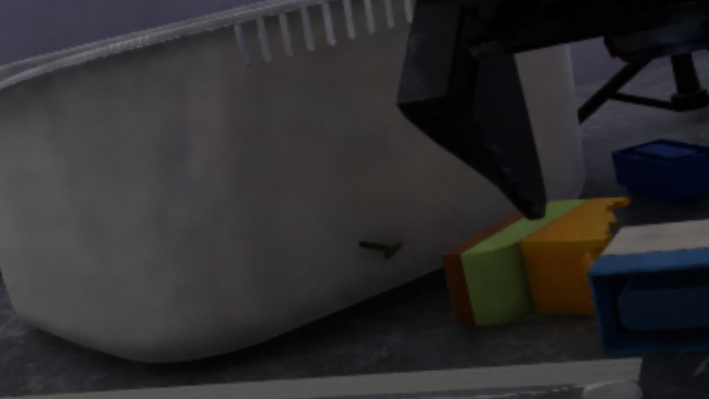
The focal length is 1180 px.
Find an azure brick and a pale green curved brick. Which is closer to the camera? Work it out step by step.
Azure brick: pixel (639, 308), depth ≈ 42.0 cm
Pale green curved brick: pixel (489, 274), depth ≈ 48.9 cm
Comparison: 42.0 < 48.9
Closer to the camera: azure brick
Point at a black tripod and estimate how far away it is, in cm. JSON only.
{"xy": [683, 99], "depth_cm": 82.1}
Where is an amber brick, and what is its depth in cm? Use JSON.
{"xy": [557, 291], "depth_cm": 48.4}
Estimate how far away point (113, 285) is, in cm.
52.7
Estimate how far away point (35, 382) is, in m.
0.568
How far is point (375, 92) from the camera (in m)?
0.544
